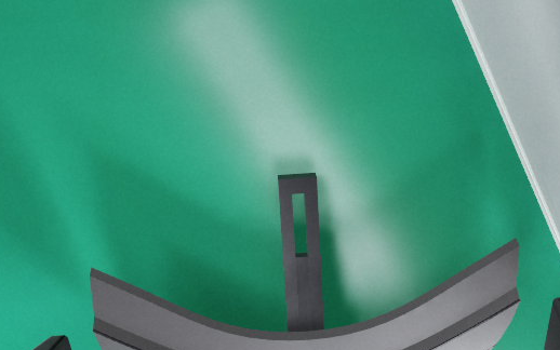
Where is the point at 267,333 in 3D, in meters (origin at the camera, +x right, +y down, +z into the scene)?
(-0.002, 0.029, 0.108)

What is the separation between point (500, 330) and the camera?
112 millimetres

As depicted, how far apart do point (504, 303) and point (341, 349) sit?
0.031m

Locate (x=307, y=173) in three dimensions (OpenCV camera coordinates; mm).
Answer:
(5, 0, 113)

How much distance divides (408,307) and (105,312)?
5.4cm

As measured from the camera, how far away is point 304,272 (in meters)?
0.116

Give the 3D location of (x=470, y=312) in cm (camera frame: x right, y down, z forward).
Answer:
(3.5, 2.5, 11.0)

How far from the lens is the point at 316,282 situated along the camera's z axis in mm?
116

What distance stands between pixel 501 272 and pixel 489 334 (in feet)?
0.052

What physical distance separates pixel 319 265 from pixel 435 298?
2.3cm

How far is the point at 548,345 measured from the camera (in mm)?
109

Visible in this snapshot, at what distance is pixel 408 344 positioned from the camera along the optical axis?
113mm

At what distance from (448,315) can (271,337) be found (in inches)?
1.27

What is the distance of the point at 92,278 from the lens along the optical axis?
0.099 meters

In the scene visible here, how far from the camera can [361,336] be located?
0.109 m

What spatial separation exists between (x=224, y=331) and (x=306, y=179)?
0.101 ft

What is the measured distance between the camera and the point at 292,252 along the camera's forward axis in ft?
0.374

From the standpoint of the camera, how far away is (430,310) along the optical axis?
106 millimetres
